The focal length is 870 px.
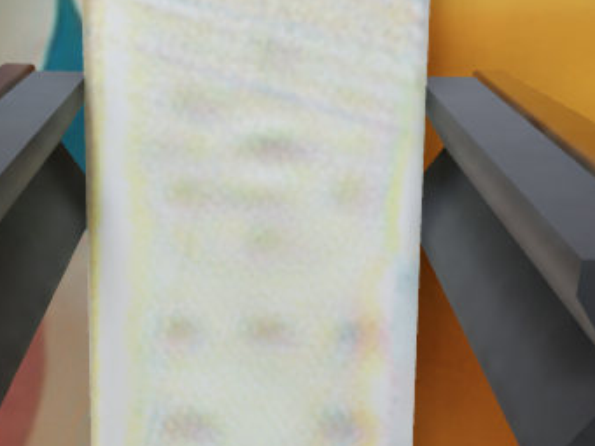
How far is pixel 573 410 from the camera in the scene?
0.219 ft

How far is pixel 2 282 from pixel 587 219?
2.07 inches

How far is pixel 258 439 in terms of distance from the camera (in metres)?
0.113

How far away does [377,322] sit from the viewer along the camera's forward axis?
11.2cm

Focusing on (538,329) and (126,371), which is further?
(126,371)

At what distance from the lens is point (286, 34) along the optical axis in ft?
0.356

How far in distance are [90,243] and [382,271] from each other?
0.038 meters

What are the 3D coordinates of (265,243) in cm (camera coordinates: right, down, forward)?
(-0.4, 0.3, 11.1)

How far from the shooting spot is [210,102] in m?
0.109

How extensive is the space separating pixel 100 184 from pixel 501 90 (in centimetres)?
5.1

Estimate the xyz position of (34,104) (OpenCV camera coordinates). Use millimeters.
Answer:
(-30, -13, 96)

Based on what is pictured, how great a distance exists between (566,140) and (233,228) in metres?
0.043

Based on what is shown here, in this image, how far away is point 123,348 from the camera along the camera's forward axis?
112 millimetres

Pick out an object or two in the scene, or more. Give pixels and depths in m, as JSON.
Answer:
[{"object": "white remote control", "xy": [226, 111], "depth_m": 0.109}]

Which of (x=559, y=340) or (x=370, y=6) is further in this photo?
(x=370, y=6)

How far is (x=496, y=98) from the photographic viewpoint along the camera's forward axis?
0.105 metres

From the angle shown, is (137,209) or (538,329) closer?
(538,329)

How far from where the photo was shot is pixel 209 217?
0.362 ft
